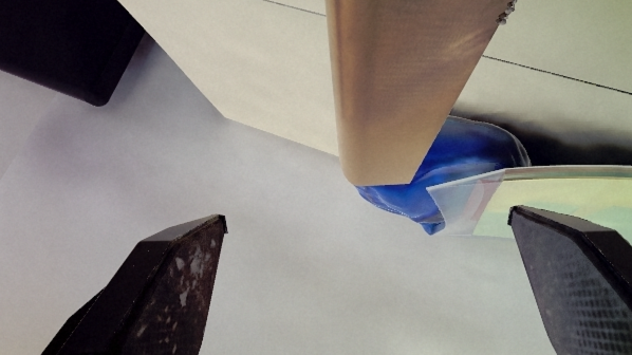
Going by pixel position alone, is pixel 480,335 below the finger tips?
Yes.
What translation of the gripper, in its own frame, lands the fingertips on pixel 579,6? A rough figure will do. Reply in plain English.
The fingertips will meet pixel 579,6 after a gripper-frame move of 13 cm right, 4 cm up and 17 cm forward.
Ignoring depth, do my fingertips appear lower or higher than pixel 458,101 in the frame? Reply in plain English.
The fingertips are lower in the frame.
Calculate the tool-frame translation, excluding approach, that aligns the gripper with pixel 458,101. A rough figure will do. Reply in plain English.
The in-plane displacement from the gripper axis to pixel 458,101 amounts to 11 cm right and 6 cm down.
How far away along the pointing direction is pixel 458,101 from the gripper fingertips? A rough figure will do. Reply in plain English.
Moving straight along its axis, the tool tip reaches the level of pixel 458,101 after 30 cm.
